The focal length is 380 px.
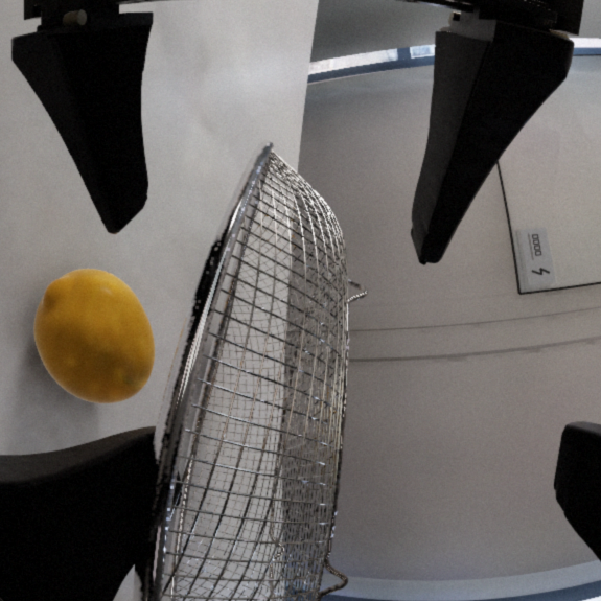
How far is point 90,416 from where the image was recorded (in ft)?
0.618

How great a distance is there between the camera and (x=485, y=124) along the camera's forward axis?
0.239ft

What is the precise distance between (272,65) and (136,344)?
0.415 metres

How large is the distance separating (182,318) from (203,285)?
0.631 ft

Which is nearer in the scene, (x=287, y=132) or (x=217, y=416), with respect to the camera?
(x=217, y=416)

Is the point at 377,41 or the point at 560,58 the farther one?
the point at 377,41

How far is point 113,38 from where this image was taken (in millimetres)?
87

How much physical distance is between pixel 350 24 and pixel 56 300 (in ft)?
4.469

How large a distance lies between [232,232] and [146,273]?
0.155 meters

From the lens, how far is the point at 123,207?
0.383 ft

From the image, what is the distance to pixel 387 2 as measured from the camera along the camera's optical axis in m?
1.044

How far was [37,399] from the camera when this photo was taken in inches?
6.14

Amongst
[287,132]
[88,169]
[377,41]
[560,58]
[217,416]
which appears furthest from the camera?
[377,41]

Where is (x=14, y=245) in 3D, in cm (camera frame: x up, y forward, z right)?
(1.7, 14.5, -13.7)

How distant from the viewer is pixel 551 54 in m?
0.053

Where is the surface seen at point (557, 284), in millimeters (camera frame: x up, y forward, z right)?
(11, 724, 578)

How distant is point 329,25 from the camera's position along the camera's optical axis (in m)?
1.100

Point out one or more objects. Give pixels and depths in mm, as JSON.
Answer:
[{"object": "yellow lemon", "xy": [90, 353], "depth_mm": 138}, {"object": "silver wire mesh basket", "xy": [181, 382], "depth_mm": 83}]
